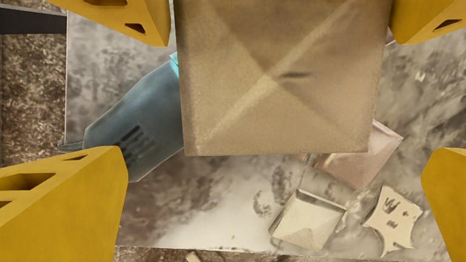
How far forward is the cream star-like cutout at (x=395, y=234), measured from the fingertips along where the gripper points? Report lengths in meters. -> Roughly 0.146 m ahead of the tips.
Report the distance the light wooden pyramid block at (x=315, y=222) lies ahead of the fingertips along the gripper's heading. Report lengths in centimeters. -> About 13.0 cm.
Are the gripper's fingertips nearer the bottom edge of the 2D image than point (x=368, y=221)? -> No.
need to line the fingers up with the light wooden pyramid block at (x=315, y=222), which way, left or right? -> Easy: right.
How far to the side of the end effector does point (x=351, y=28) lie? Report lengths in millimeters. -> 25 mm right or so.
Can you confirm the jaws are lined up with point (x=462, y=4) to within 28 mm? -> No
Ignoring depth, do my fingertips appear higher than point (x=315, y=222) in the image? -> Yes.
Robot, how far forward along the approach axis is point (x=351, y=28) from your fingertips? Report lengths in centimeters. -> Point (x=351, y=28): 2.6 cm.
